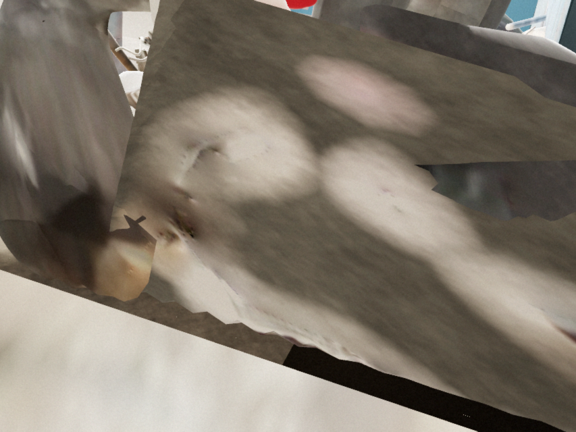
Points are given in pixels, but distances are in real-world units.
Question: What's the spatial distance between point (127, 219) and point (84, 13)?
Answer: 33.1 centimeters

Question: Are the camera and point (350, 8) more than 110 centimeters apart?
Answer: No

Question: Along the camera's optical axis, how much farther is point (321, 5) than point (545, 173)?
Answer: 14.2 centimeters

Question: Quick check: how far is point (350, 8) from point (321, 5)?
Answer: 4.6 centimeters

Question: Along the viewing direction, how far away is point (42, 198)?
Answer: 76.2 centimeters

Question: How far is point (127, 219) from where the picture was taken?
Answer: 72.8 centimeters

